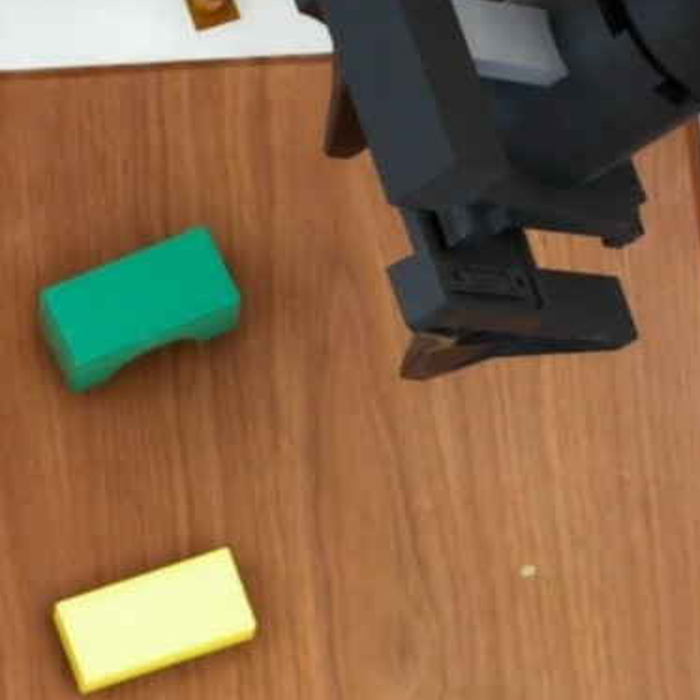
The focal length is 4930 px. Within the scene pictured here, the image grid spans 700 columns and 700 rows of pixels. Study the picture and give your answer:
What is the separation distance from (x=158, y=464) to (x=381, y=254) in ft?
0.353

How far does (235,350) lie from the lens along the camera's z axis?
1654 millimetres

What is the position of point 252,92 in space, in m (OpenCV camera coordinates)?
(-0.033, -0.088, 1.686)

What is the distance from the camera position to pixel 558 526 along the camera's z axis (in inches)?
64.76

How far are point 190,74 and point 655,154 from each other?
0.162 m

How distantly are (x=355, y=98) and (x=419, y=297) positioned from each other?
0.071 m

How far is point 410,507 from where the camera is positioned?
1642mm

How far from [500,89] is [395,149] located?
7.5 centimetres

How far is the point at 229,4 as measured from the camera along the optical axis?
2.507m

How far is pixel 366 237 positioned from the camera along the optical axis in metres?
1.673

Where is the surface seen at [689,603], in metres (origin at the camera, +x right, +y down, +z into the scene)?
(0.113, 0.084, 1.640)

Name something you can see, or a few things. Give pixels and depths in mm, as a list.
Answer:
- green rectangular arch block (145, 286): 1627 mm
- yellow rectangular block (139, 633): 1602 mm

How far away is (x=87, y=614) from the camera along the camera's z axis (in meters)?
1.602

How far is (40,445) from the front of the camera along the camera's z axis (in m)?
1.636

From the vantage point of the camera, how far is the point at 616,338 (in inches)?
57.10
